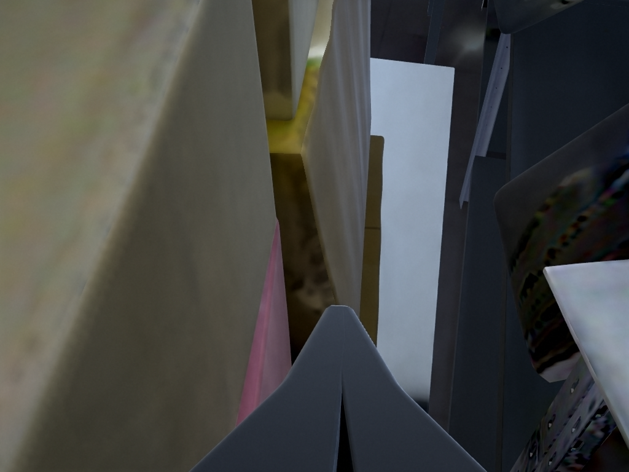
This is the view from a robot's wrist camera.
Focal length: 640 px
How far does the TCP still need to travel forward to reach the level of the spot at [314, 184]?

about 0.107 metres

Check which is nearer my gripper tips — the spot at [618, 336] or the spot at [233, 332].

the spot at [233, 332]

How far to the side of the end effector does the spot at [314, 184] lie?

left: 0.009 metres

